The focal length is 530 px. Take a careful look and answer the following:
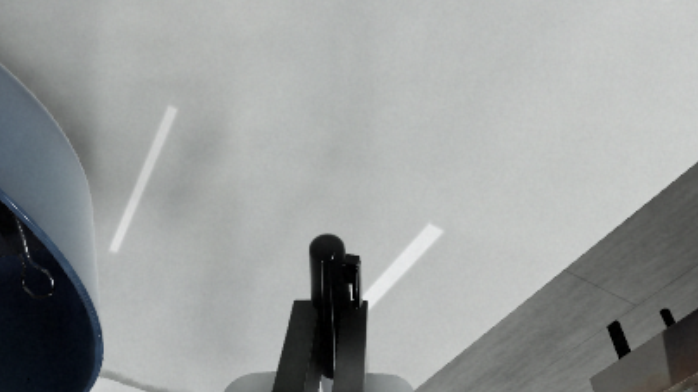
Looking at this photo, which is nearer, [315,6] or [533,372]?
[315,6]

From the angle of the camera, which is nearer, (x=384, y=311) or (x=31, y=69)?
(x=31, y=69)

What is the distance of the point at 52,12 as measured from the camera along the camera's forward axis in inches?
6.60

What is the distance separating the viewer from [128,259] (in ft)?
0.767

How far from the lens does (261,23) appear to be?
0.166m

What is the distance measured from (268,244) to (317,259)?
0.312 feet

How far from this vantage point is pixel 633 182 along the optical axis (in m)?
0.196

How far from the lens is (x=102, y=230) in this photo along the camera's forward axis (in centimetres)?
22.3

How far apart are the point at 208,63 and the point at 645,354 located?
535 millimetres

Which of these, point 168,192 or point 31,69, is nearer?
point 31,69

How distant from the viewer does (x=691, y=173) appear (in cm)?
121.1

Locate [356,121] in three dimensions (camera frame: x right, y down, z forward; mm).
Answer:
(3, -25, 185)

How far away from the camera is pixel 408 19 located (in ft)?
0.533

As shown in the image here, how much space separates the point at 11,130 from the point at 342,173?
101 mm

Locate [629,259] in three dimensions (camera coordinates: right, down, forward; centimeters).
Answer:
(76.7, 17.4, 139.8)

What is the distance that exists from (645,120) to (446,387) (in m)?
1.812

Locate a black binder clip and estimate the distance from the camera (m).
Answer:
(11, 232), 0.200 m

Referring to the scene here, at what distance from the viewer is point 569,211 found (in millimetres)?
206
